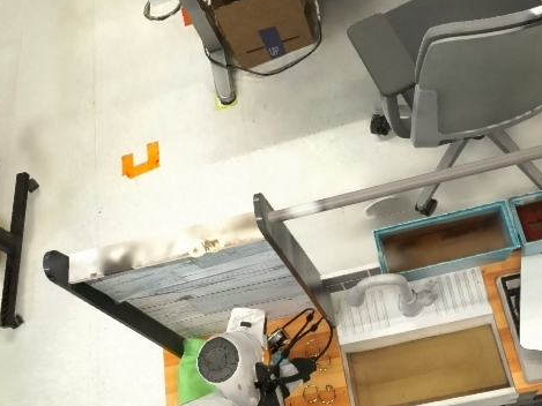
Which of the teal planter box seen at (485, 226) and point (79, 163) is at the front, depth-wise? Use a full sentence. Comparing the teal planter box seen at (485, 226) with point (79, 163), the nearer to the camera is the teal planter box seen at (485, 226).
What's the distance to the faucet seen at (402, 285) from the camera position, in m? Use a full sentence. The distance between the lens and the faucet seen at (402, 285) is 1.14 meters.
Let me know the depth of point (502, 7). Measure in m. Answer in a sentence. The distance from the camera to point (502, 7) comes out to 1.70 meters.
